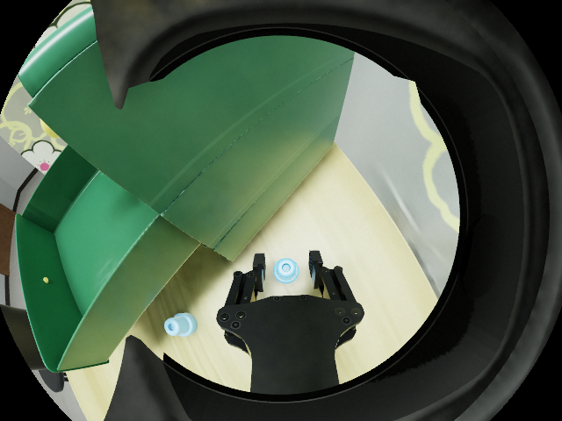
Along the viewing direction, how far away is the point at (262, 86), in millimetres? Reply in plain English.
It's roughly 90 mm from the lens.

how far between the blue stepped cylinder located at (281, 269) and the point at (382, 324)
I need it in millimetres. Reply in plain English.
135 mm

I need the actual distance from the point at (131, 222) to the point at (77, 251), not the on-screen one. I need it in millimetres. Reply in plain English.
Close to 90 mm.

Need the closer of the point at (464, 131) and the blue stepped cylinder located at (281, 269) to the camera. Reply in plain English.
The point at (464, 131) is nearer.

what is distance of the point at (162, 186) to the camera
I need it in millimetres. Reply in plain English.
The depth is 78 mm.

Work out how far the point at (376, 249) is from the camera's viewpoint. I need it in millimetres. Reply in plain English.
The camera is 221 mm from the point at (376, 249).

